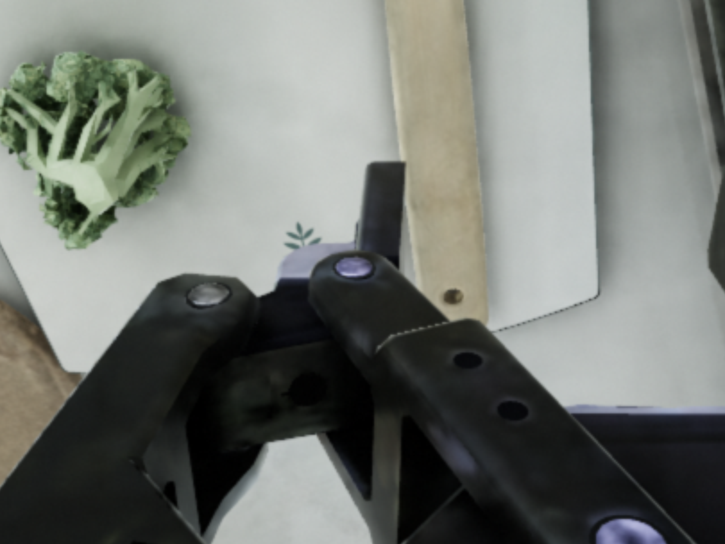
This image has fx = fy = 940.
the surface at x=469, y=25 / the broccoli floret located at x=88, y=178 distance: 125mm
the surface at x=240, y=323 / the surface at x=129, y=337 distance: 13mm
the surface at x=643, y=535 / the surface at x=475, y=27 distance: 235mm
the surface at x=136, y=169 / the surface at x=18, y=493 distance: 217mm
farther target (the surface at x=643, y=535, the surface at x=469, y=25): the surface at x=469, y=25
